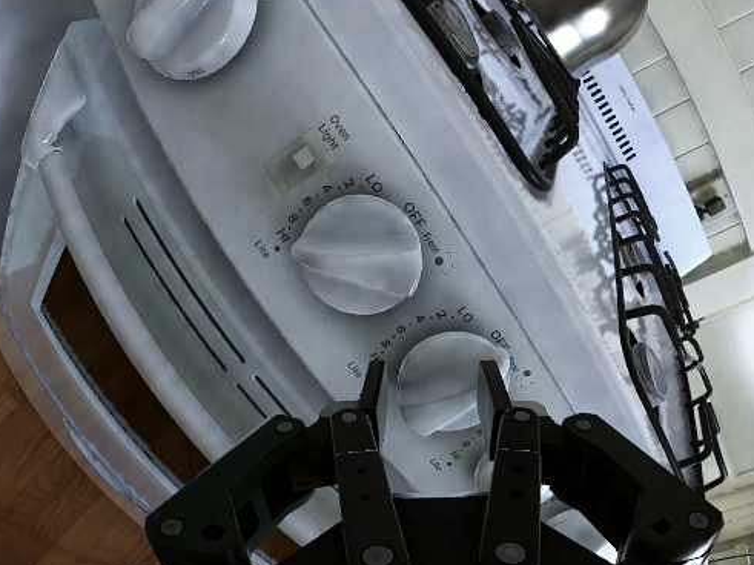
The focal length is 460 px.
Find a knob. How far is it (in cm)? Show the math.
Position in the image: (350, 247)
Endpoints: (305, 282), (414, 227)
Size in the image = √((414 − 305)² + (282 − 227)²) = 122 px
Real size ≈ 5.1 cm
Depth = focal length × real size / size in the image = 460 × 5.1 / 122 = 19.2 cm
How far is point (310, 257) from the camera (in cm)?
17.4
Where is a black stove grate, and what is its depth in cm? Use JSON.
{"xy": [565, 108], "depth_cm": 24.5}
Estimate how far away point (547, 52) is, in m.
0.329
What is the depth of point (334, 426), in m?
0.127
